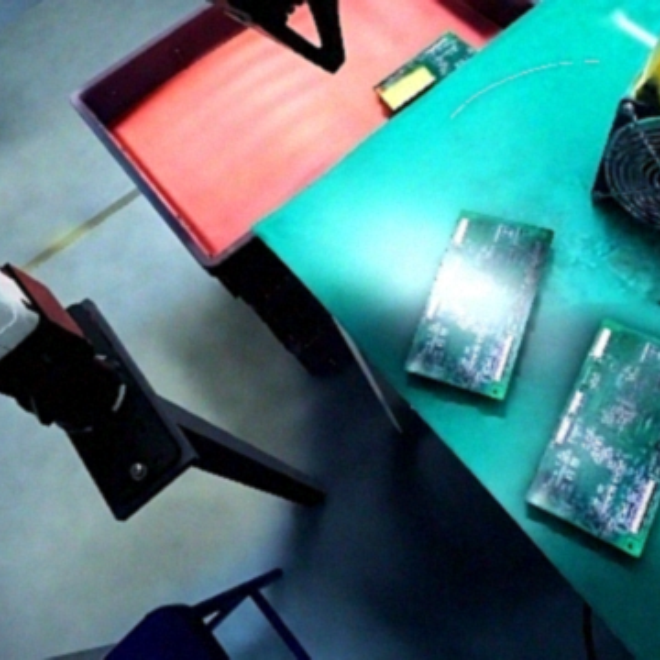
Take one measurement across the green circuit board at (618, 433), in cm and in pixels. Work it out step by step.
Actual size ≈ 16.3 cm
Endpoints: (581, 528), (656, 337)
Size in pixels = √((656 − 581)² + (528 − 337)²) = 205 px
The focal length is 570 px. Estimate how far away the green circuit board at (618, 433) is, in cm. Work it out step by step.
Distance = focal length × actual size ÷ size in pixels = 570 × 16.3 ÷ 205 = 45.3 cm
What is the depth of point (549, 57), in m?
0.606
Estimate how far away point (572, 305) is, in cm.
49.6
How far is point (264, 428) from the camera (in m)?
1.278
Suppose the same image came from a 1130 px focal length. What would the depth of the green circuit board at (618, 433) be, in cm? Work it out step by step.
Distance = focal length × actual size ÷ size in pixels = 1130 × 16.3 ÷ 205 = 89.8 cm
